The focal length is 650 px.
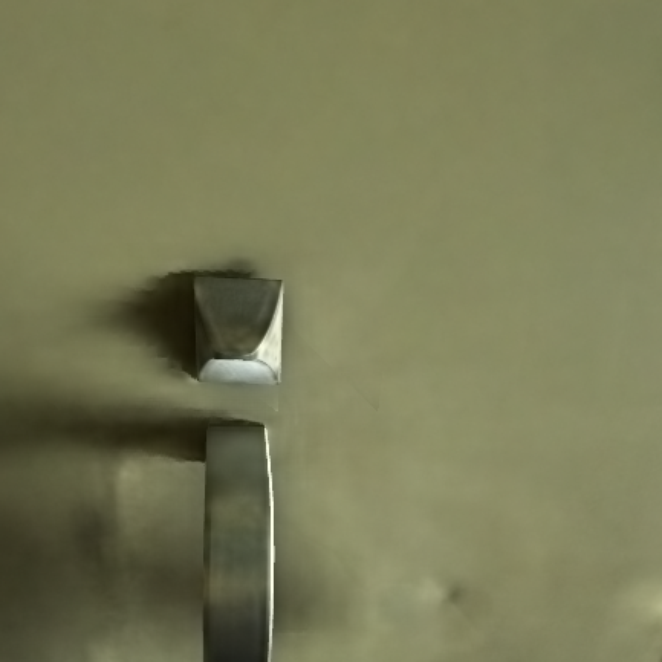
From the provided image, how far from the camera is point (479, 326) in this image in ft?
0.35

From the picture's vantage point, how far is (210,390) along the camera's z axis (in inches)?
4.01

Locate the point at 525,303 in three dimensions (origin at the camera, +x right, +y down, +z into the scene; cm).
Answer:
(2.7, -0.3, 10.5)

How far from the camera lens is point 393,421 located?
109 mm

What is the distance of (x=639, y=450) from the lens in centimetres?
11.7

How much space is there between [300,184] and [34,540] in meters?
0.08

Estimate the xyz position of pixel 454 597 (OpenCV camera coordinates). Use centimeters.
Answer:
(2.2, 5.1, 12.3)

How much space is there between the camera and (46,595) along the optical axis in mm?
110

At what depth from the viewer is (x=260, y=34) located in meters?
0.09

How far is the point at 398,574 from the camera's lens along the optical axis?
0.391 ft

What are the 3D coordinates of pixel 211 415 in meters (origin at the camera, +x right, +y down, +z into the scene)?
(-0.020, 0.014, 0.103)

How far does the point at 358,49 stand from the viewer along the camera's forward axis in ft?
0.30

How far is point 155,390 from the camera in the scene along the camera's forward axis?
100 mm
